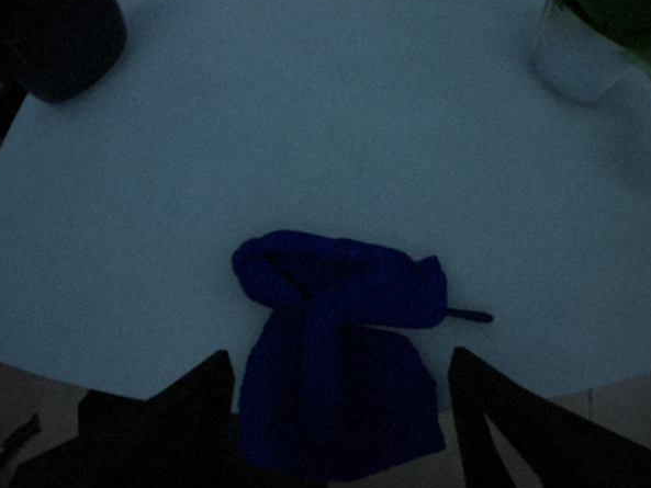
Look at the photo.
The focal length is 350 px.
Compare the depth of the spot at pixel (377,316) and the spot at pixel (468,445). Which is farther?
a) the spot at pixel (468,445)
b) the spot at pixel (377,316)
b) the spot at pixel (377,316)
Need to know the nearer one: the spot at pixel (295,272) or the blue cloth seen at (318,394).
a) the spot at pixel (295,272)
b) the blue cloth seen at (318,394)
b) the blue cloth seen at (318,394)
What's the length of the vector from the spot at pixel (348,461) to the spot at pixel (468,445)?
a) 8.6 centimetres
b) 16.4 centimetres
a) 8.6 centimetres
